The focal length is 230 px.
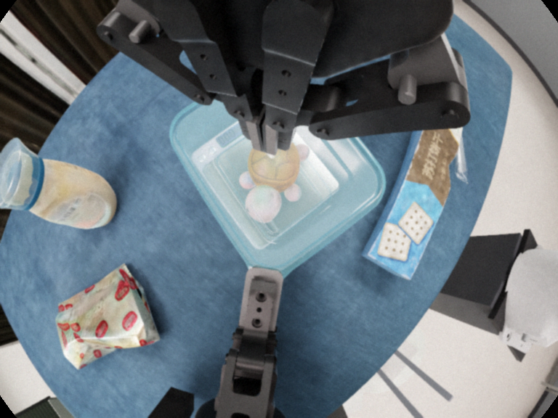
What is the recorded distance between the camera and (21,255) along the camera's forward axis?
0.692 feet

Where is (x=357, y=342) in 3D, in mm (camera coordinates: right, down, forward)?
(85, 146, 212)

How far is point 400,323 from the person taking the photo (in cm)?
21.5

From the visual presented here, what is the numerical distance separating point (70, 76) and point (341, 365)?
0.649 meters

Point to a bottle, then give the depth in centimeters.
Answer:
[86,202], 17.1 centimeters

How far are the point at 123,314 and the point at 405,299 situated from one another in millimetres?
300

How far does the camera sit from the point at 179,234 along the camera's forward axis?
22.4cm

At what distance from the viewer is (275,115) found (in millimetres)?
84

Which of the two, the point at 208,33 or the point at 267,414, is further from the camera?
the point at 267,414

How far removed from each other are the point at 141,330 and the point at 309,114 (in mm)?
231

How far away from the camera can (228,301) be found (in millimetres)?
217

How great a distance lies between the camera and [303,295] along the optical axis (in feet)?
0.718

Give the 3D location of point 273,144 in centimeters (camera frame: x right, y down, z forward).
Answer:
(-0.3, -3.3, 11.4)

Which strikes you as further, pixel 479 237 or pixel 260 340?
pixel 479 237

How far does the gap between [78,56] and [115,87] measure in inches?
7.89

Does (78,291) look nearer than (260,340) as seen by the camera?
No

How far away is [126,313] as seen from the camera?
0.179 meters

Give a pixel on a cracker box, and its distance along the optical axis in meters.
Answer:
(426, 152), 0.192 meters

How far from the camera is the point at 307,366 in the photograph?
208 millimetres
